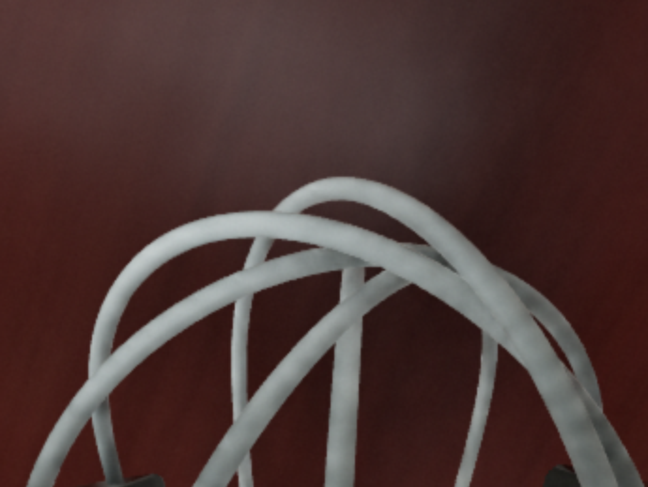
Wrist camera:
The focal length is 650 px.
I need to know: is the white whisk at [491, 284] nearer the camera than the spot at pixel [647, 461] is? Answer yes or no.
yes

In three-dimensional space, how far apart are the spot at pixel [493, 89] and the white whisk at [491, 284], in centimetres? Leave out the unit.
8.2

What distance separates the spot at pixel [637, 251] from the camera, in centimetres? Leave out the unit.
11.9

Depth reading at the spot at pixel [493, 89], in centimetres? Leave out the unit.
11.0

what depth is the spot at pixel [487, 25] at
In centimetres, please. Leave out the unit.
10.7

Along the viewing direction, how far away is the spot at pixel [609, 245], in centimetres? Leave out the unit.
11.8

